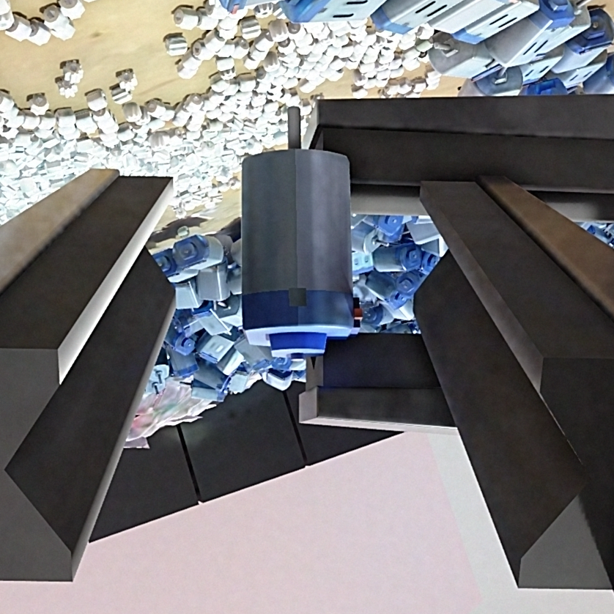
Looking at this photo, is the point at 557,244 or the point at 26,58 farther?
the point at 26,58

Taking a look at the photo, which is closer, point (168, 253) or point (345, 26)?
point (345, 26)

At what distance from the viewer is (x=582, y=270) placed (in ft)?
0.256

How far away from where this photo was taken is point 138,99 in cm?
27.2

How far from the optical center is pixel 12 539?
65 mm

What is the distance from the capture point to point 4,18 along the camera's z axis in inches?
7.42

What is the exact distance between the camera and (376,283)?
0.560 metres

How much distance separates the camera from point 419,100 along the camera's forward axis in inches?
5.00

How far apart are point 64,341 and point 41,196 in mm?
272

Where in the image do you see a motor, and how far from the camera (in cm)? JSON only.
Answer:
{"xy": [305, 186], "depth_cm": 11.1}

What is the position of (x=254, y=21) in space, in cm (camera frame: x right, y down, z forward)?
(-1.5, -8.0, 23.7)

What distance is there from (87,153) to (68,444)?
23.8cm

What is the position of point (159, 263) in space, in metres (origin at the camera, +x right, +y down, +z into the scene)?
(-0.080, -0.024, 0.462)

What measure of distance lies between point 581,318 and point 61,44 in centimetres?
18.6

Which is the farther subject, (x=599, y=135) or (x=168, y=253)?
(x=168, y=253)

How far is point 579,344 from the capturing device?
0.064m

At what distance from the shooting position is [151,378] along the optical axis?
615mm

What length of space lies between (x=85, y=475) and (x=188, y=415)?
48.68 inches
